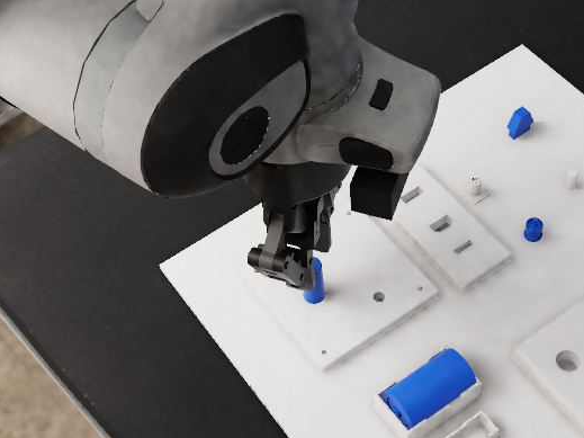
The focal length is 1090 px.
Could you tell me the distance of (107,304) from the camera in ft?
2.849

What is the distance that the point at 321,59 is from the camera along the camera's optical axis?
1.901ft

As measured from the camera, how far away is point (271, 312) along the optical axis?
2.769 feet

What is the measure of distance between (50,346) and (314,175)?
0.305 meters

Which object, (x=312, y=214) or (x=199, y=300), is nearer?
(x=312, y=214)

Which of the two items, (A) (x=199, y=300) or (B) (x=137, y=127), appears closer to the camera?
(B) (x=137, y=127)

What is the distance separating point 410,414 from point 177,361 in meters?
0.188

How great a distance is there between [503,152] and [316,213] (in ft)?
0.871

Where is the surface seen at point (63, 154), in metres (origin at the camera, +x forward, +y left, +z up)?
(0.963, 0.202, 0.057)

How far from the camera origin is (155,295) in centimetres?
87.0

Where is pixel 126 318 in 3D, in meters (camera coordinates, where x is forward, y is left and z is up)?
(0.860, 0.130, -0.078)

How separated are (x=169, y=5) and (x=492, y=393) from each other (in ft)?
1.359

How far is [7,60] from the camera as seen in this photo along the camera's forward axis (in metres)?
0.540

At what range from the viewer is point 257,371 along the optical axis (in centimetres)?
81.6

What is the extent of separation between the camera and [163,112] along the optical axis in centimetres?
49.6

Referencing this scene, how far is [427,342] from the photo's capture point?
0.818 meters

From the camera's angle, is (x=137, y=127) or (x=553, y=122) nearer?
(x=137, y=127)

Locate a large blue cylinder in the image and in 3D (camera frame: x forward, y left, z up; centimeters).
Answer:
(445,377), at (76.4, -10.7, -11.1)
